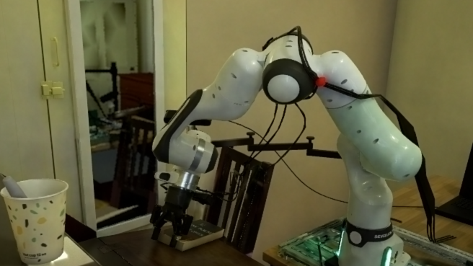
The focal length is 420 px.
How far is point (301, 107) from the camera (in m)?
2.495
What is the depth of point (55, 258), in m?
0.639
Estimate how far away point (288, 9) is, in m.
2.231
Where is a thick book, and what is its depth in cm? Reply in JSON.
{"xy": [198, 228], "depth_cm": 134.8}
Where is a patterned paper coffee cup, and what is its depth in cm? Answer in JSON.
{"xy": [42, 205], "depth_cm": 59.5}
